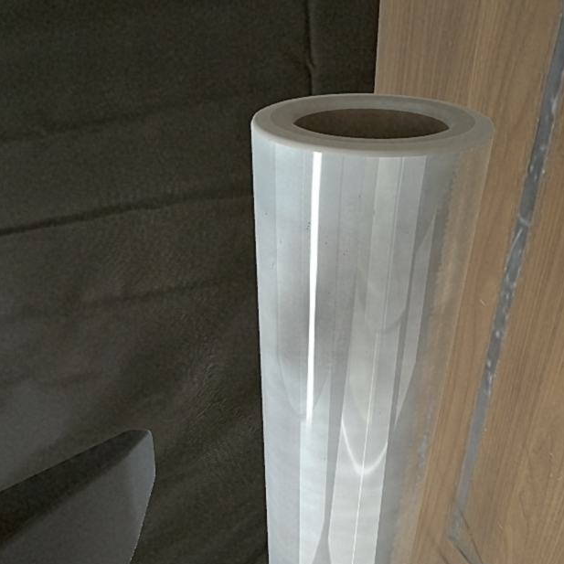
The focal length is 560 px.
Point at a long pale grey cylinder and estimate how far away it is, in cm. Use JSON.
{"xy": [364, 282], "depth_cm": 9.8}
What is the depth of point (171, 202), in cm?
62.7
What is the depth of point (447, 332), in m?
0.113
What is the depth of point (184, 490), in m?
0.856
